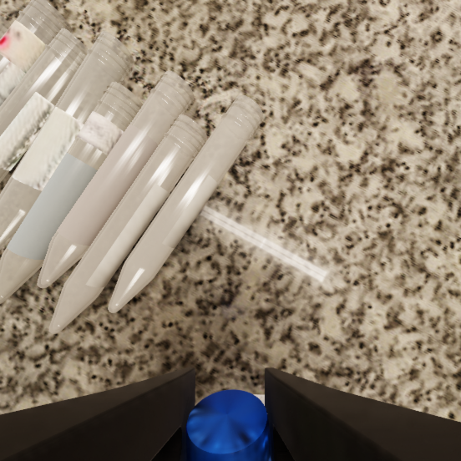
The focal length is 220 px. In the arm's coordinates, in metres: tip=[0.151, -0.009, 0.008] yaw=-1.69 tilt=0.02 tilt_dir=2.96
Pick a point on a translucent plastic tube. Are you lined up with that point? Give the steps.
Translucent plastic tube: pixel (75, 295)
Spot straight below the gripper: (233, 330)
Gap right in the picture ≈ -0.070 m
Gap up in the picture ≈ 0.021 m
Picture right, in the arm's axes = (cos(yaw), sin(yaw)) = (cos(-1.69), sin(-1.69)) = (-0.119, -0.993)
Picture up, in the arm's axes = (-sin(yaw), cos(yaw)) = (0.993, -0.119)
Move = gap right × picture right + gap up × picture up = -0.070 × (-0.119, -0.993) + 0.021 × (0.993, -0.119) = (0.029, 0.067) m
Goal = tip + move = (0.151, -0.009) + (0.029, 0.067) = (0.180, 0.058) m
Length of the move = √(0.029² + 0.067²) = 0.073 m
Lined up (within 0.02 m)? 0.073 ≥ 0.02, so no
